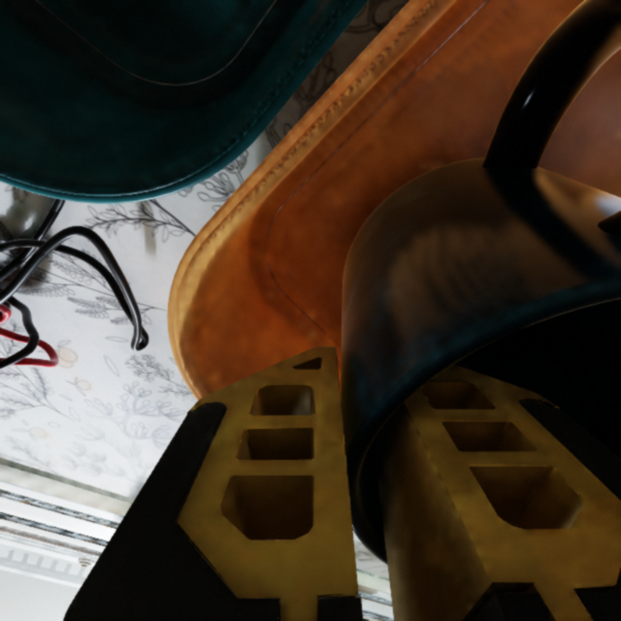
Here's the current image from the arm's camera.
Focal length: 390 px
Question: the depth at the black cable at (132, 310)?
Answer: Looks like 6.0 inches.

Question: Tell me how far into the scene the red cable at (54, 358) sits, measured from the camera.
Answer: Roughly 6.7 inches from the viewpoint.

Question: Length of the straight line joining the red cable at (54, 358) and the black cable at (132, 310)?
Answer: 2.0 inches or so.

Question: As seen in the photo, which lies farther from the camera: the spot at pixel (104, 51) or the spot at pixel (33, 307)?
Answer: The spot at pixel (33, 307) sits farther back.

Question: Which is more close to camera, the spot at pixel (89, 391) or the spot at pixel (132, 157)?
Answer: The spot at pixel (132, 157) is closest.

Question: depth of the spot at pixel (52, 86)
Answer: About 4.2 inches.

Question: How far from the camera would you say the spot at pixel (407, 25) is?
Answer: 2.6 inches or so.

